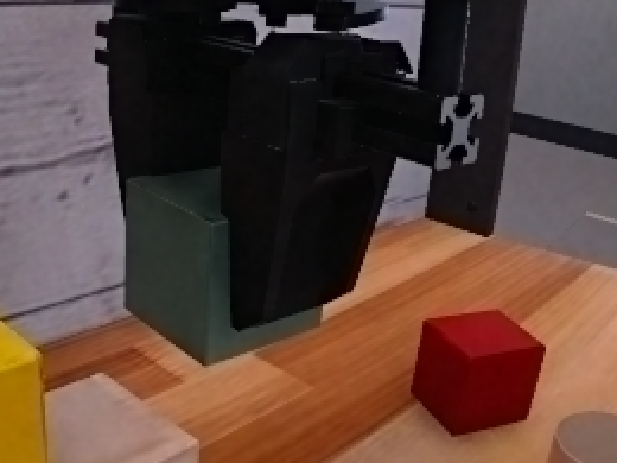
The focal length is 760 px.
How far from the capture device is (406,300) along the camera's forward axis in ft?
1.097

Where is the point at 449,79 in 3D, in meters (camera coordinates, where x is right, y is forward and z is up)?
(0.020, 0.104, 0.021)

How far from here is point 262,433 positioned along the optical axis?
23.2cm

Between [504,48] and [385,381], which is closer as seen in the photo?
[385,381]

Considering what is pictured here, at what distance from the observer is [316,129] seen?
0.116 m

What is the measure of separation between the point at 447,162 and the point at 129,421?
0.074 meters

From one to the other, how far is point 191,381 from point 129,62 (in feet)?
0.458

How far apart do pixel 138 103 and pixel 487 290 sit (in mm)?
243

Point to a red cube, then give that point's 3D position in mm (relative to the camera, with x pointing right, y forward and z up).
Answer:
(478, 369), at (52, 229, -43)

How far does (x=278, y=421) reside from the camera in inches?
9.41

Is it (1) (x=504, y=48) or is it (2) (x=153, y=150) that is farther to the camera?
(1) (x=504, y=48)

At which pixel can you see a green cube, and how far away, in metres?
[188,276], 0.135 metres

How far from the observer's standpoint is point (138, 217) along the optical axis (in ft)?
0.472

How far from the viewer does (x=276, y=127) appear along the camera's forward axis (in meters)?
0.113

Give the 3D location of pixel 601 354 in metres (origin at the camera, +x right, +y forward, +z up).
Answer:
(0.120, 0.297, -0.053)

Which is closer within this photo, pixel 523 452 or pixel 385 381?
pixel 523 452

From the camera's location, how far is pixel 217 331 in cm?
13.6

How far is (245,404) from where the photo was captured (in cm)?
24.6

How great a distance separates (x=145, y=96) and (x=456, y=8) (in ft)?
0.219
